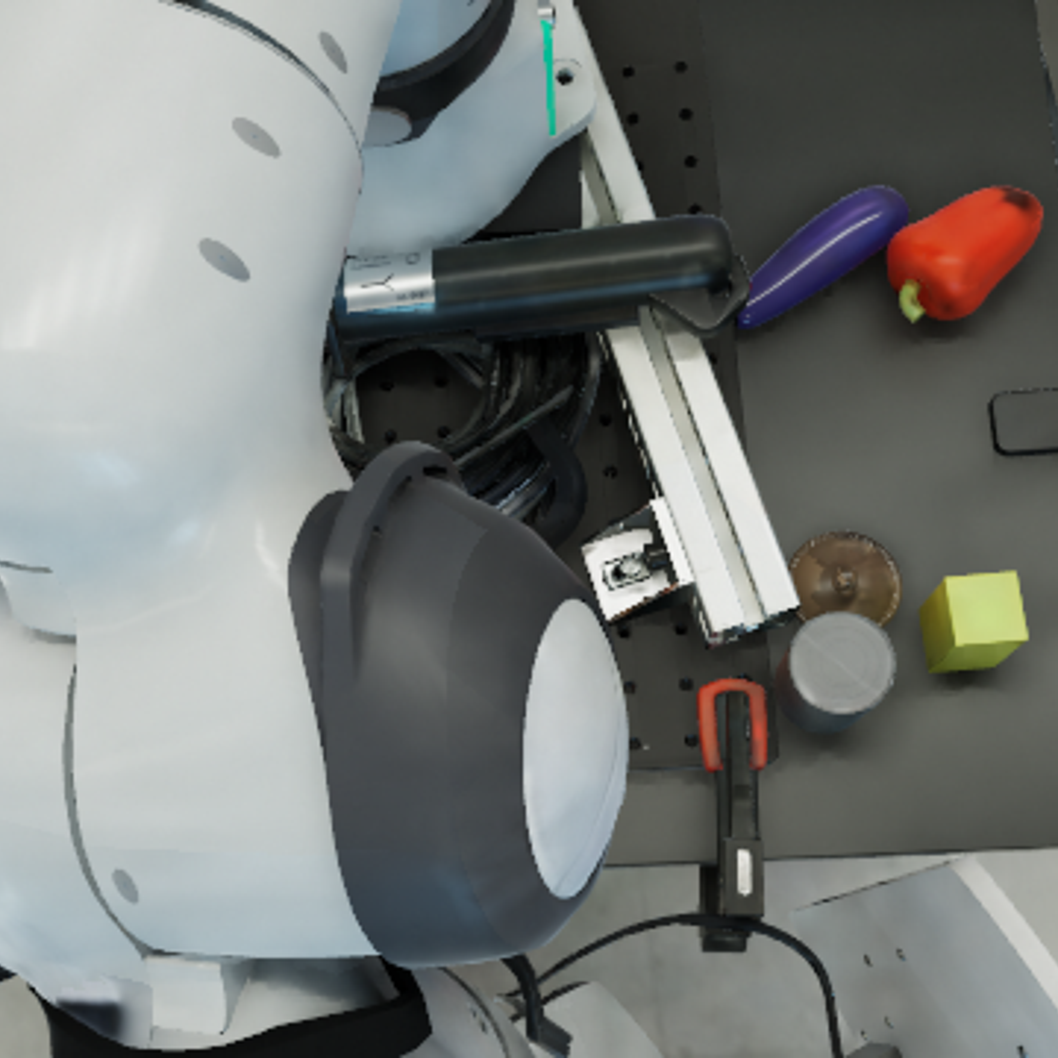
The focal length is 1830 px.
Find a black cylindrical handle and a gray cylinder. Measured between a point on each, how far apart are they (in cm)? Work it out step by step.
Black cylindrical handle: at (598, 292), depth ≈ 79.5 cm
Gray cylinder: at (818, 668), depth ≈ 76.5 cm
Offset across the image ≈ 18.4 cm
Depth offset = 79.5 − 76.5 = 3.0 cm
Distance = √(offset across the image² + depth offset²) = √(18.4² + 3.0²) = 18.6 cm
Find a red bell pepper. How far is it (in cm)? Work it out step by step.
Pixel: (938, 263)
Edges: (894, 290), (1042, 216)
Apparent span = √((1042 − 894)² + (290 − 216)²) = 165 px
Actual span ≈ 7.3 cm
Depth = focal length × actual span ÷ apparent span = 1830 × 7.3 ÷ 165 = 81.0 cm
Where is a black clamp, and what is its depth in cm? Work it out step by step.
Pixel: (721, 891)
Edges: (731, 679), (731, 916)
Apparent span = 916 − 679 = 237 px
Actual span ≈ 10.6 cm
Depth = focal length × actual span ÷ apparent span = 1830 × 10.6 ÷ 237 = 81.8 cm
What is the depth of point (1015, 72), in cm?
88.8
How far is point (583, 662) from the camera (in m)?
0.407
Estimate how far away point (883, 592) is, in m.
0.821
